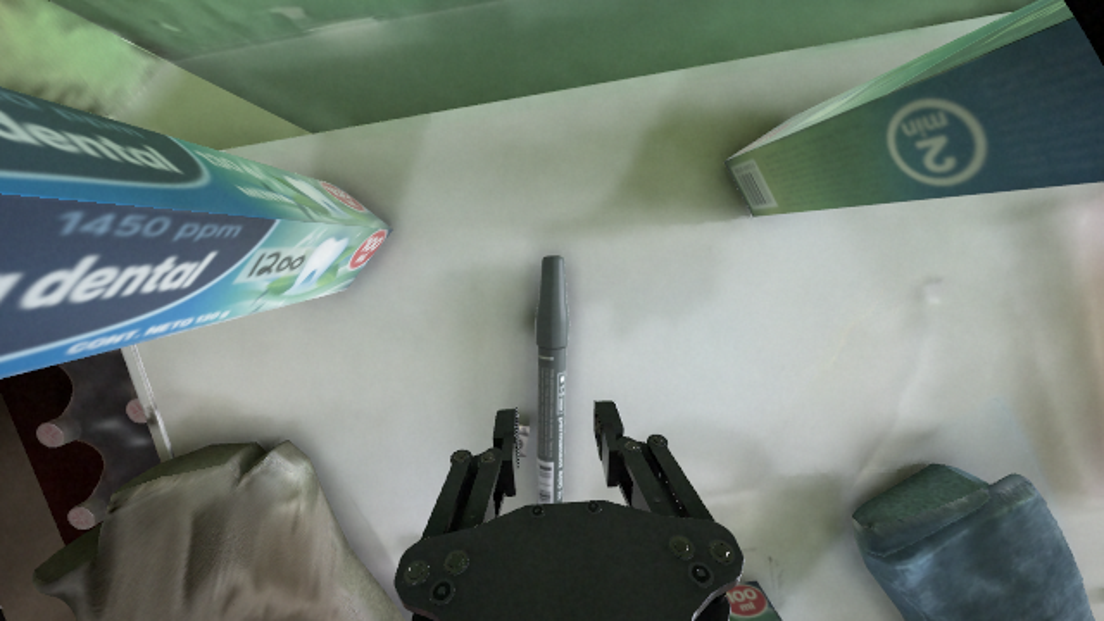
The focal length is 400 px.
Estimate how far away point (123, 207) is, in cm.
6.8
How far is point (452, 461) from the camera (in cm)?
14.2
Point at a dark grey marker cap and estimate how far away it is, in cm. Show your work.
Pixel: (558, 313)
Edge pixels: (552, 255), (552, 348)
Size in pixels = 348 - 255 = 93 px
True size ≈ 4.5 cm
Distance = focal length · true size / size in pixels = 400 · 4.5 / 93 = 19.4 cm
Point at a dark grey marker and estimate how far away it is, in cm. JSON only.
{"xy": [547, 397], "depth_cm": 20.1}
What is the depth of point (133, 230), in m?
0.072
